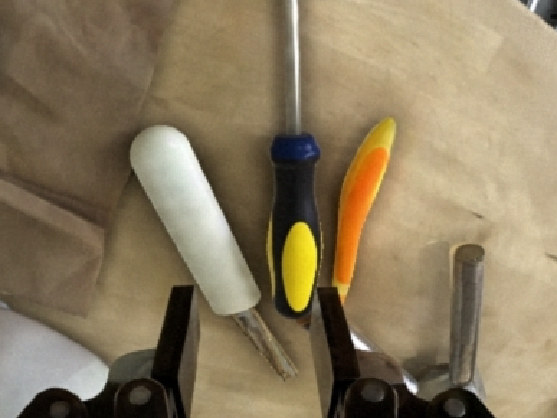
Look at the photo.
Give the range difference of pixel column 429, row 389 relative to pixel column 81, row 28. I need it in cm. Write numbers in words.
Ten centimetres.

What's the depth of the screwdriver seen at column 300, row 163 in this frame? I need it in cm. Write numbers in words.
Eighteen centimetres.

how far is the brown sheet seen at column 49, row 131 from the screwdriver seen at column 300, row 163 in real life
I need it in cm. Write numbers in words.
Twelve centimetres.

